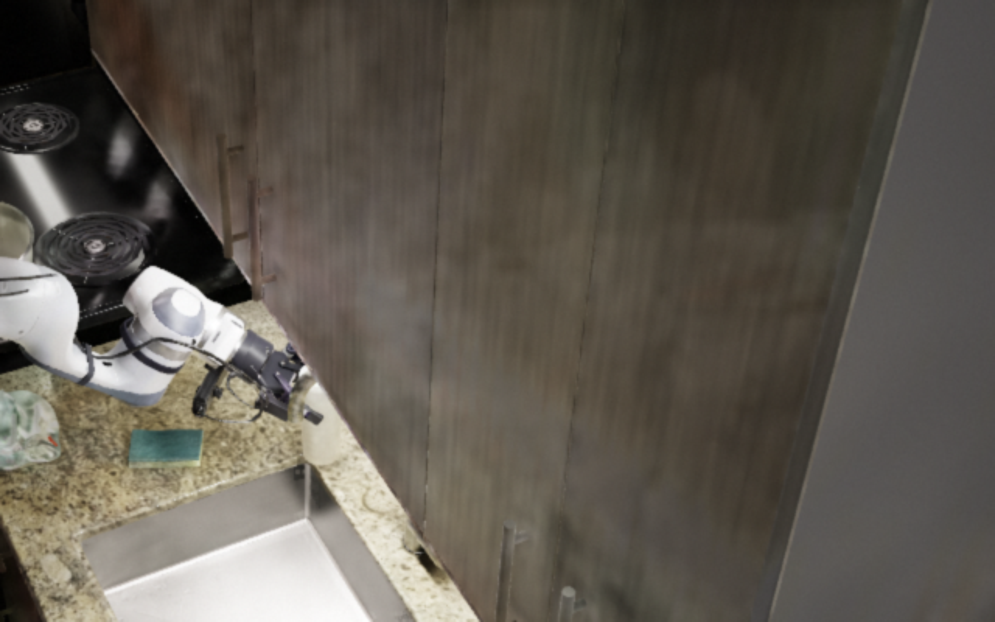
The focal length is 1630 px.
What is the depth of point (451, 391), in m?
1.565
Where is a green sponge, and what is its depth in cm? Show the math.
Pixel: (143, 450)
Endpoints: (129, 448), (201, 448)
Span in the image = 201 - 129 = 72 px
True span ≈ 11.5 cm
Depth = focal length * true span / span in the image = 1630 * 11.5 / 72 = 260.3 cm
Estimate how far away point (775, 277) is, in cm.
103.0
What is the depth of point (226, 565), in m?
2.668
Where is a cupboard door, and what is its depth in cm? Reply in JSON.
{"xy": [516, 344], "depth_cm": 140.3}
